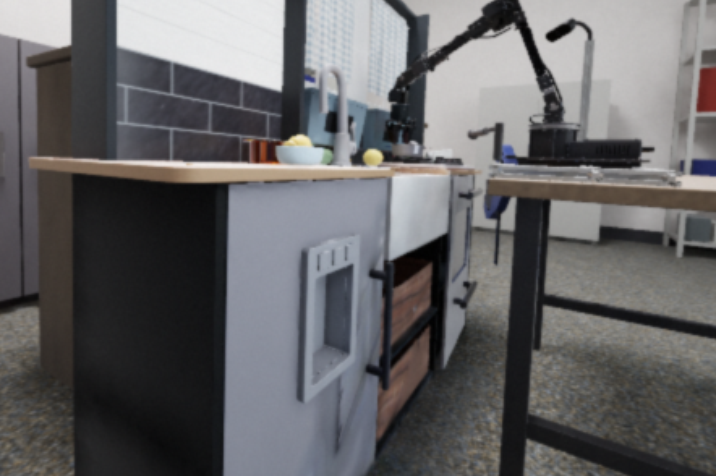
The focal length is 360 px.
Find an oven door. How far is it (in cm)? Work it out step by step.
Pixel: (457, 258)
Opposite edges: (458, 338), (467, 175)
Apparent span = sqrt((467 - 458)^2 + (338 - 175)^2) = 163 px
Real span: about 48.5 cm
Depth = focal length * real span / apparent span = 360 * 48.5 / 163 = 107.1 cm
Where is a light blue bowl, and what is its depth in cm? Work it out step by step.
Pixel: (311, 154)
Opposite edges: (277, 154), (322, 157)
Apparent span = sqrt((322 - 277)^2 + (157 - 154)^2) = 45 px
Real span: about 6.9 cm
Depth = focal length * real span / apparent span = 360 * 6.9 / 45 = 55.2 cm
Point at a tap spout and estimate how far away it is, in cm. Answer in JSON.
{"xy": [334, 72], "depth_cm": 80.1}
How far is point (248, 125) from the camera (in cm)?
64.4
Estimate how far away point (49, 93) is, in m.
0.833
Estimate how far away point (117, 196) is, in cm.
40.0
